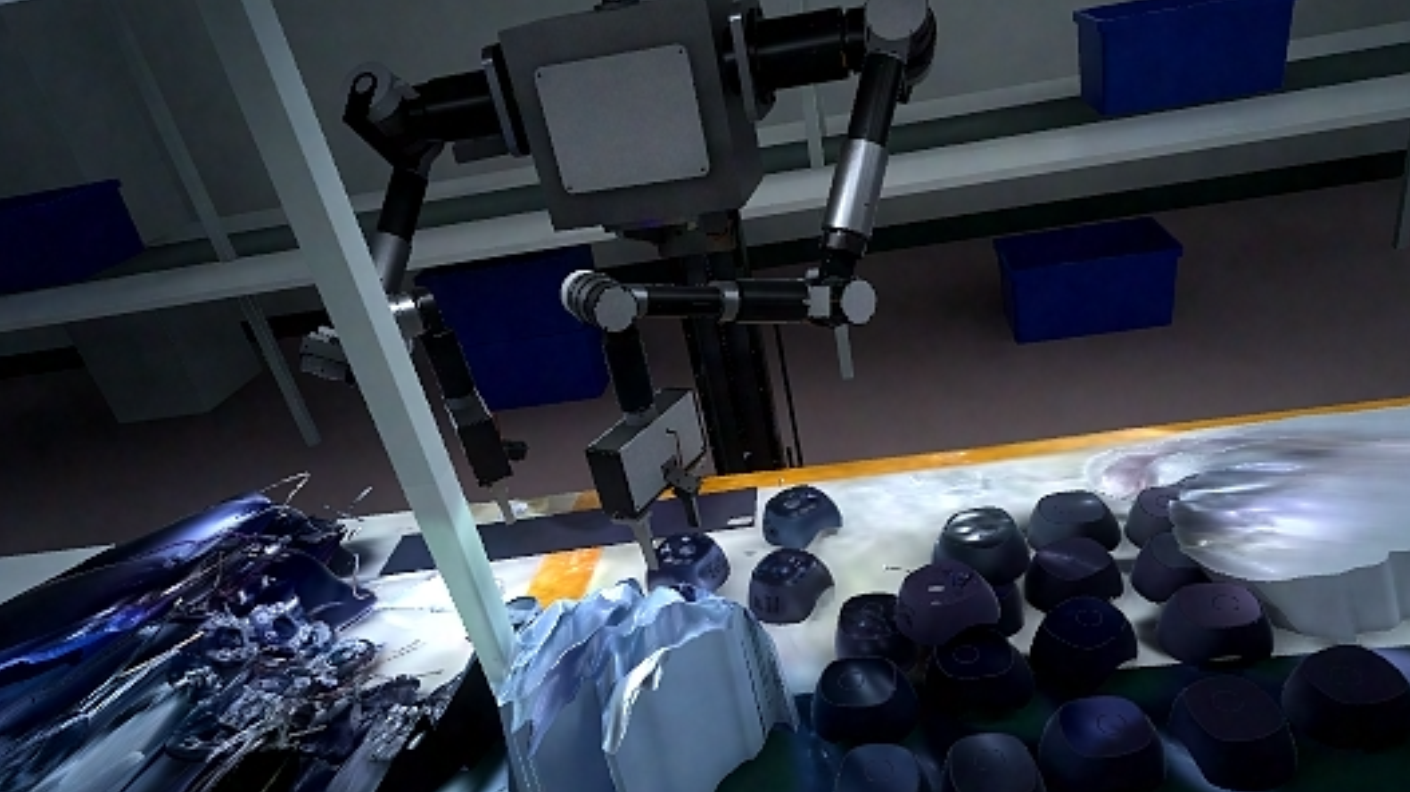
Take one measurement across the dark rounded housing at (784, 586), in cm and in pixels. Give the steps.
Physical size ≈ 8.2 cm
Opposite edges: (757, 564), (812, 608)
Apparent size = √((812 − 757)² + (608 − 564)²) = 70 px
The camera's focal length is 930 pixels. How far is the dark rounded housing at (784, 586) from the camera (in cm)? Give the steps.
Depth = focal length × physical size / apparent size = 930 × 8.2 / 70 = 108.9 cm
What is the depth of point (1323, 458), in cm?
102.6
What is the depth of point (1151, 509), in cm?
103.8
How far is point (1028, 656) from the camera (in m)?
0.929
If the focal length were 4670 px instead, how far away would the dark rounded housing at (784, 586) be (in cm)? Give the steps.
Depth = focal length × physical size / apparent size = 4670 × 8.2 / 70 = 547.1 cm
